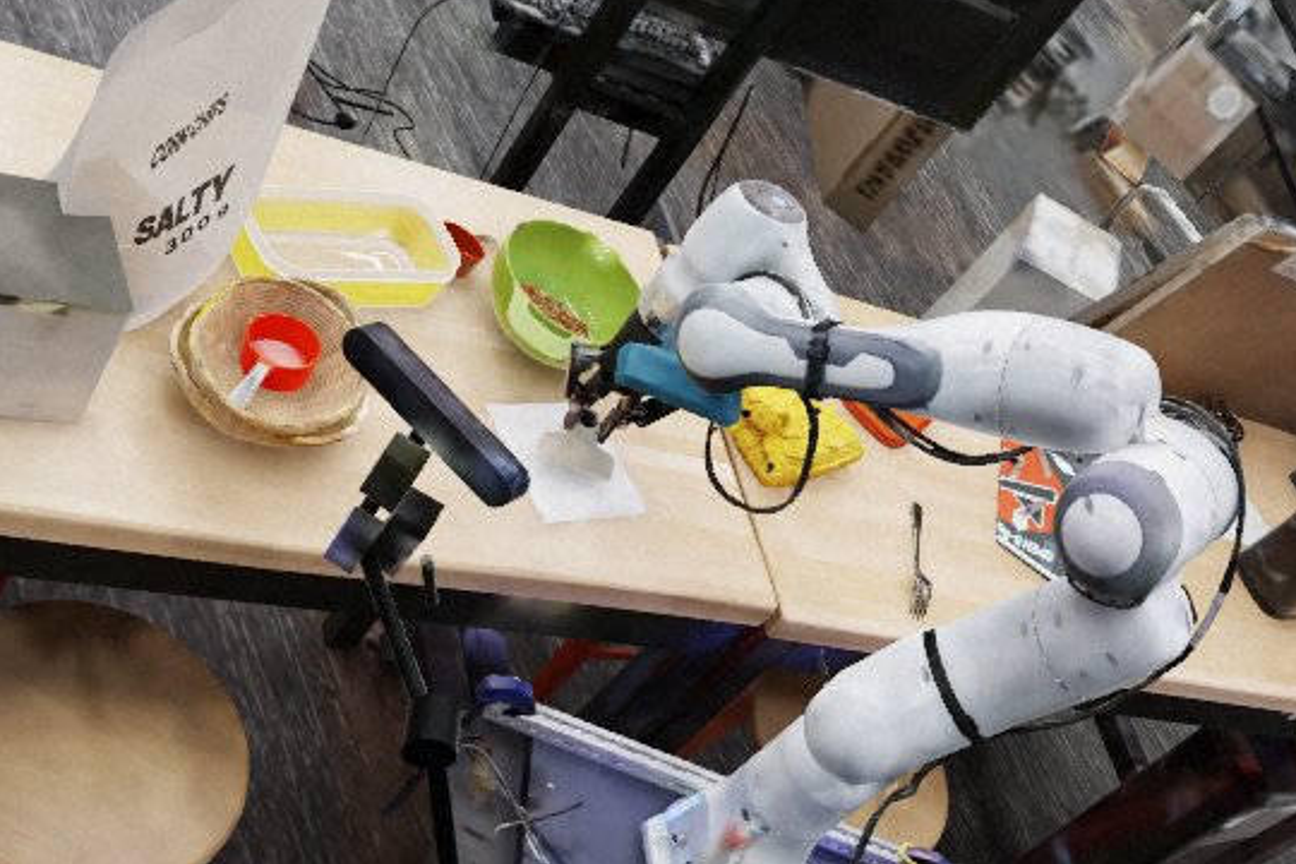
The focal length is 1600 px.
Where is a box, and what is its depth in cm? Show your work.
Position in the image: (37, 334)
Opposite edges: (9, 419), (48, 180)
Span in pixels = sqrt((48 - 9)**2 + (419 - 180)**2) = 242 px
Actual span ~ 20.5 cm
Distance = focal length * actual span / span in pixels = 1600 * 20.5 / 242 = 135.5 cm
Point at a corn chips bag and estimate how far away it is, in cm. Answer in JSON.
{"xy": [236, 68], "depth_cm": 137.8}
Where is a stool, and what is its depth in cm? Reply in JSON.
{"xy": [94, 709], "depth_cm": 163.3}
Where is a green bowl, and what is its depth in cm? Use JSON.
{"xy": [584, 277], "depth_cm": 189.3}
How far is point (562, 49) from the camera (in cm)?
288.8
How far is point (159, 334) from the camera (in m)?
1.53
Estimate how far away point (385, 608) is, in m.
1.23
